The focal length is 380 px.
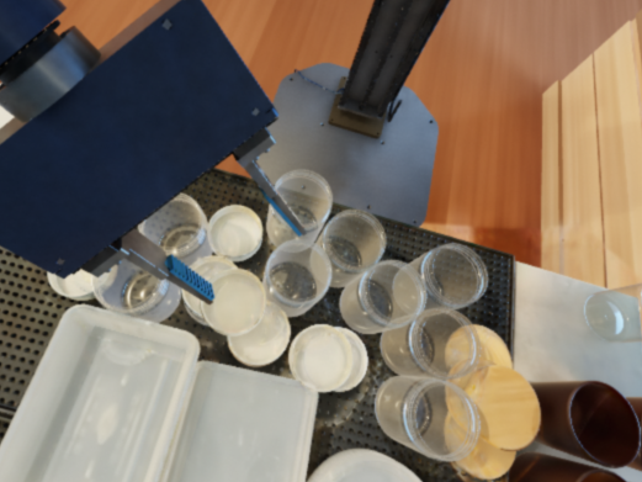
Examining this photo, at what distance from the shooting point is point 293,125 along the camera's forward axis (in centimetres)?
113.6

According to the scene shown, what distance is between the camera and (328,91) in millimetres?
1197

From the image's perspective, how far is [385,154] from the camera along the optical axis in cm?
116.5

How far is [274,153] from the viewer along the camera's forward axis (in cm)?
109.5

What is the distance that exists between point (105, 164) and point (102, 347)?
243 millimetres

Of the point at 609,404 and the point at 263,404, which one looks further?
the point at 609,404

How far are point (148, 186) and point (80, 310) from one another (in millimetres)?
203

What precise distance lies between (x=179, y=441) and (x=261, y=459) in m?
0.074

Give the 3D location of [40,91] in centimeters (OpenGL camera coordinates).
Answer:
(-12.3, 6.6, -15.1)

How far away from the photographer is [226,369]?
36.0 cm

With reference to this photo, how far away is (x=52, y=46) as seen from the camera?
0.155 meters

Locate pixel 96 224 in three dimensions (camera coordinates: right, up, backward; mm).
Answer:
(-128, 11, -203)

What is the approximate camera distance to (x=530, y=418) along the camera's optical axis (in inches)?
15.24

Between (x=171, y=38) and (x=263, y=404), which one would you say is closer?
(x=171, y=38)

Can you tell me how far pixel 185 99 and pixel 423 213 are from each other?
3.317 feet

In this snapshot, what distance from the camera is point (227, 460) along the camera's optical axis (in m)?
0.344

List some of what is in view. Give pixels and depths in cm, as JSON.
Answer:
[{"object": "brown tumbler", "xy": [564, 419], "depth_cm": 37.2}]

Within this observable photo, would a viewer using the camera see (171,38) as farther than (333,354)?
No
